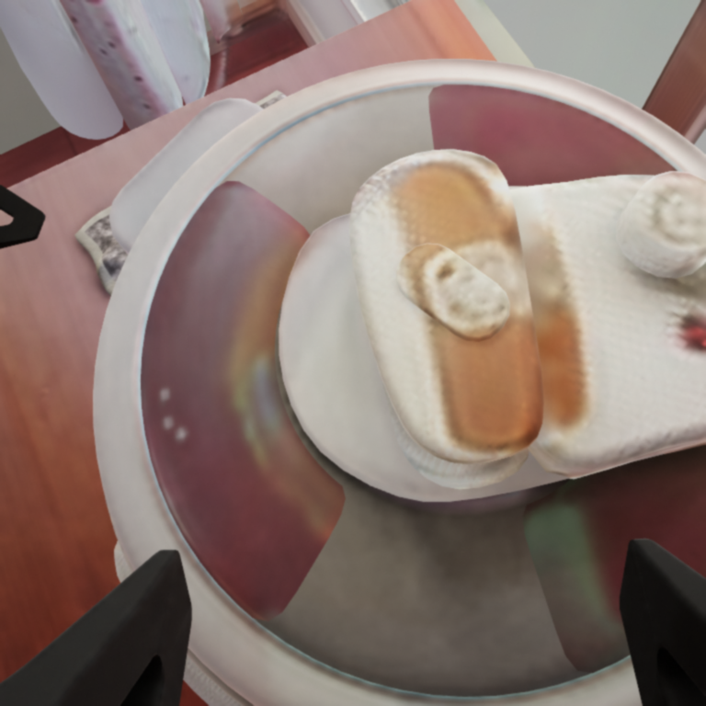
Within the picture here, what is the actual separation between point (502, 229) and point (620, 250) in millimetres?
38

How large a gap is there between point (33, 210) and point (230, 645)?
0.807 ft

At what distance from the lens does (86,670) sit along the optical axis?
0.08 metres

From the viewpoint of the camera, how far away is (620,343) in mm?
203

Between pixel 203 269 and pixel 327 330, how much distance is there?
0.179 feet

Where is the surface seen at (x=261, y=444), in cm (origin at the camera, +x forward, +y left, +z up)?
(22.9, 2.9, -2.9)

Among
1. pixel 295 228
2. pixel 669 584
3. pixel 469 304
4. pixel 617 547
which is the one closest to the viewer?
pixel 669 584

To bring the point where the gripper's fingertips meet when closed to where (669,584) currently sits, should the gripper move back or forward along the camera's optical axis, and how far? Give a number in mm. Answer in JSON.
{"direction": "back", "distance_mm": 20}

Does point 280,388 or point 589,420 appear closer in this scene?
point 589,420

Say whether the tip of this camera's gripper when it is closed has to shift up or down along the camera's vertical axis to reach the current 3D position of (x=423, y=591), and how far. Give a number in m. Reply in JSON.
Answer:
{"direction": "down", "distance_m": 0.037}

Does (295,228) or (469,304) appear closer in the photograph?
(469,304)

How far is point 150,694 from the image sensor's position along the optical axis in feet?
0.32

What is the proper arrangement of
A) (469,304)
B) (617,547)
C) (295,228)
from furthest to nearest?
(295,228) → (617,547) → (469,304)

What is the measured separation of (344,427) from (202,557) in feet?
0.20

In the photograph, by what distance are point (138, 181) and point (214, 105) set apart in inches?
2.00

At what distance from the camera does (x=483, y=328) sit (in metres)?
0.19

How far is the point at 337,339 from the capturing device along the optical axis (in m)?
0.23

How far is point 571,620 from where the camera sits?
211 mm

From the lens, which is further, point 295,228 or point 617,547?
point 295,228

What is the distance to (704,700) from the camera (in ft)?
0.30

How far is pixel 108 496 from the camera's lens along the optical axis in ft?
0.81

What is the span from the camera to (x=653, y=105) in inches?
27.29

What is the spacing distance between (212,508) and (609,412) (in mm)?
124

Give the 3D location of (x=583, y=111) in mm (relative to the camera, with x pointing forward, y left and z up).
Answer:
(268, -86, 90)

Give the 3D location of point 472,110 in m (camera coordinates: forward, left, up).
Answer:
(0.264, -0.044, 0.089)

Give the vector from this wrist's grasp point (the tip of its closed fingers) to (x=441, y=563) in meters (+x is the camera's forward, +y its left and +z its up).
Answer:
(0.105, -0.019, -0.029)

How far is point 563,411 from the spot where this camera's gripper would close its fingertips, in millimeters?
104
